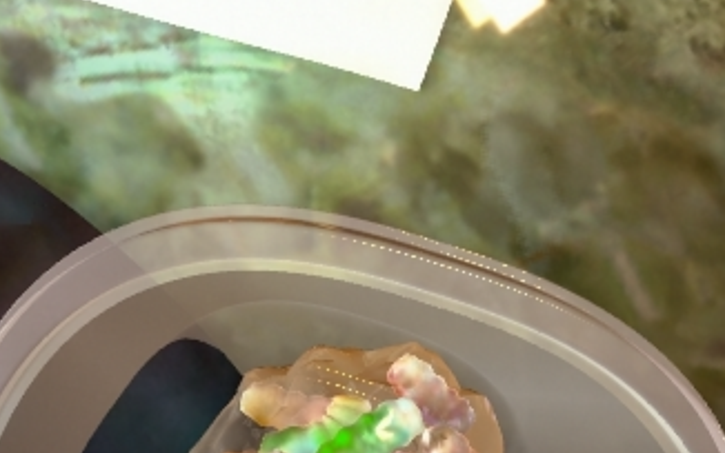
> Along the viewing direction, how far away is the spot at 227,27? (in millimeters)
roughly 234 mm
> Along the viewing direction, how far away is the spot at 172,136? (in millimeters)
roughly 237 mm
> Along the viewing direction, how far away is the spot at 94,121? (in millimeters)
roughly 235 mm
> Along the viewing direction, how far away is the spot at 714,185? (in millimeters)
roughly 248 mm
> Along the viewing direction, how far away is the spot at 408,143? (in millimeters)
roughly 242 mm
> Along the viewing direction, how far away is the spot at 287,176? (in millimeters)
roughly 240 mm
